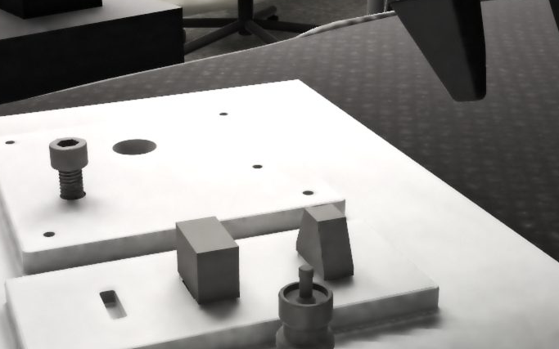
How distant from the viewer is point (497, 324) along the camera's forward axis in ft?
0.944

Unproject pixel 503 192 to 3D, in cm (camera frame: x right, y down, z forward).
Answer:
(8.5, 0.7, 39.0)

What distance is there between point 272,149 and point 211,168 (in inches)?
1.19

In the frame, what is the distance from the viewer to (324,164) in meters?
0.398

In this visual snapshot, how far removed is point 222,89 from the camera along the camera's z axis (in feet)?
1.600

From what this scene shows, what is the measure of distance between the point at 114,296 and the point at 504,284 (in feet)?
0.384

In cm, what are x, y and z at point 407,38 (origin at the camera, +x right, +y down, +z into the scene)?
(7.5, -8.0, 59.6)

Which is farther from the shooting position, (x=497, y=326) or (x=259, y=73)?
(x=259, y=73)

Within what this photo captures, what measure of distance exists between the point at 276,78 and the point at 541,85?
133mm

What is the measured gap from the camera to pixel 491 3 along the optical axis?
0.671 meters

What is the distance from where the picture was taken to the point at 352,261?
29.4cm

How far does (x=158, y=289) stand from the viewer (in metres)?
0.288

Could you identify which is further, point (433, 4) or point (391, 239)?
point (391, 239)

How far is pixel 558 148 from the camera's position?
0.433 m

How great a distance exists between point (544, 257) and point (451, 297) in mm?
42

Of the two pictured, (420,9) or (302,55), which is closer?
(420,9)

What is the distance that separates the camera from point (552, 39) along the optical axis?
594 mm

